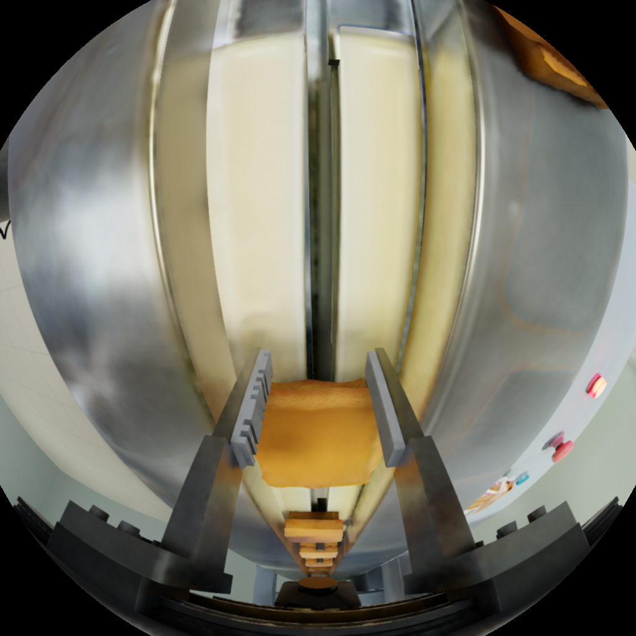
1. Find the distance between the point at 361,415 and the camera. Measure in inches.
Approximately 4.2 inches.
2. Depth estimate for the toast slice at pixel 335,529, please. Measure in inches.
Approximately 8.0 inches.
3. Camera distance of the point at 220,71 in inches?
Approximately 2.4 inches.
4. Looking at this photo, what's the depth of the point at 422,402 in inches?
Approximately 3.8 inches.
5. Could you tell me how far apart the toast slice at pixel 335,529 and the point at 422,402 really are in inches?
Approximately 9.0 inches.
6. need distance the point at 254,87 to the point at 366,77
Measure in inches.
Approximately 1.8 inches.
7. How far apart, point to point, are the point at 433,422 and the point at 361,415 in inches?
Approximately 1.3 inches.
